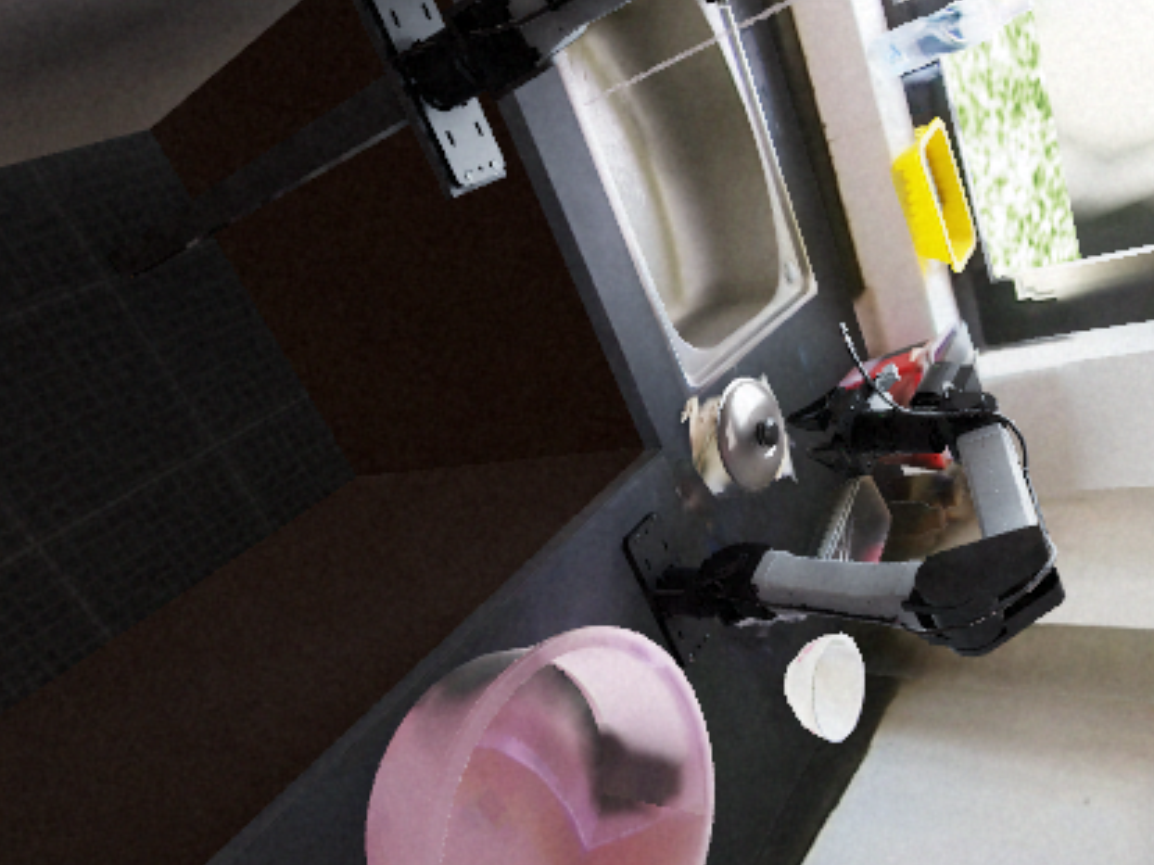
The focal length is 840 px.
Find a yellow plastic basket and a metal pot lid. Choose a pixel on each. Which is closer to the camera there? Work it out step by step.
Yellow plastic basket: at (938, 237), depth ≈ 133.4 cm
Metal pot lid: at (752, 446), depth ≈ 117.4 cm
Depths: 117.4 < 133.4
Closer: metal pot lid
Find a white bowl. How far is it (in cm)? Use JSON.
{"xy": [835, 660], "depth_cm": 132.9}
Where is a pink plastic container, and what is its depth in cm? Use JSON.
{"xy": [582, 858], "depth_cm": 93.6}
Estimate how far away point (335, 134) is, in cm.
90.8
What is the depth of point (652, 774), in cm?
93.3
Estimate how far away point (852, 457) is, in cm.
108.1
